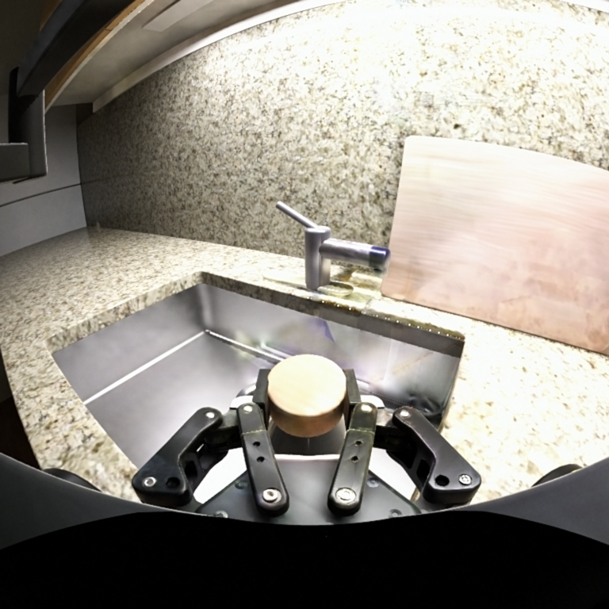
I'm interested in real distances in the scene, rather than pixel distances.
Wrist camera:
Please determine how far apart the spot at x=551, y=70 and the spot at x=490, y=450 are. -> Around 577 millimetres
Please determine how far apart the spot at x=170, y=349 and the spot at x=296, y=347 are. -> Around 303 millimetres
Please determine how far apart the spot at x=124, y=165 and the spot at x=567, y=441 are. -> Around 1468 millimetres
